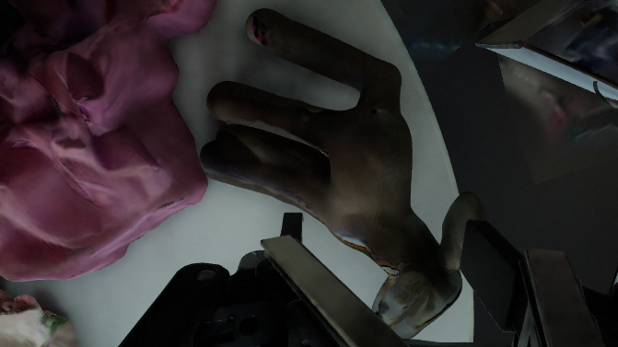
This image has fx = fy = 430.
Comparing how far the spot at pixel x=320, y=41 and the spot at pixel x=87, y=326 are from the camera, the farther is the spot at pixel x=87, y=326.
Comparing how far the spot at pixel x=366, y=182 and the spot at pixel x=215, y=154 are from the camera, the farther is the spot at pixel x=215, y=154.
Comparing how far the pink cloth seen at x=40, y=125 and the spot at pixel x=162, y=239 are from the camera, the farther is the spot at pixel x=162, y=239.
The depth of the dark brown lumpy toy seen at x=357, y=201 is 22 cm.
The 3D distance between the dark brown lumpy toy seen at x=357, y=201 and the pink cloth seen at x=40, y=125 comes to 18 cm.
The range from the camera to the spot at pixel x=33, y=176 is 25 cm.
